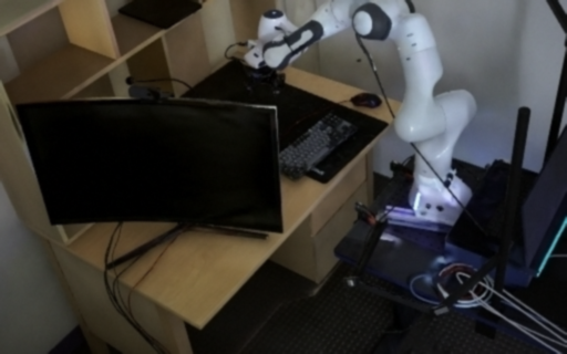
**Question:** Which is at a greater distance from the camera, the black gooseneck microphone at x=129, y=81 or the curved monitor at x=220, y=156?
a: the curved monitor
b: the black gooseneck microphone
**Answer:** b

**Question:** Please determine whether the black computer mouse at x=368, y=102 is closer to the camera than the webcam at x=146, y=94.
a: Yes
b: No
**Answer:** b

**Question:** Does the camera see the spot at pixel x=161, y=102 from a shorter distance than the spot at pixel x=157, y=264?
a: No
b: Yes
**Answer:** b

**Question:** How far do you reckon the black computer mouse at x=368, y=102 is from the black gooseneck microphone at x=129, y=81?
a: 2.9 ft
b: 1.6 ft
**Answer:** a

